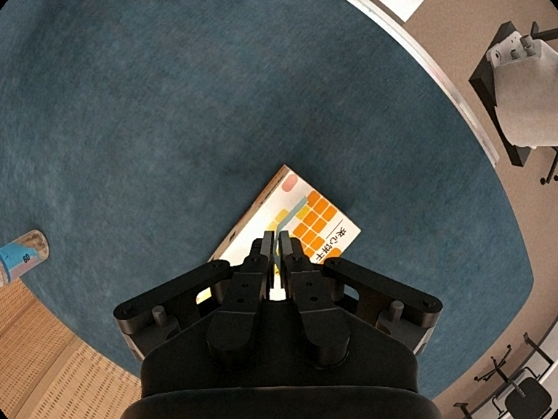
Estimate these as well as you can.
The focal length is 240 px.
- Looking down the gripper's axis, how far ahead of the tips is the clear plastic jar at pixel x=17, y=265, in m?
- 0.016 m
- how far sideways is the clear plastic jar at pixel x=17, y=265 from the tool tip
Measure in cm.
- 36.7 cm left
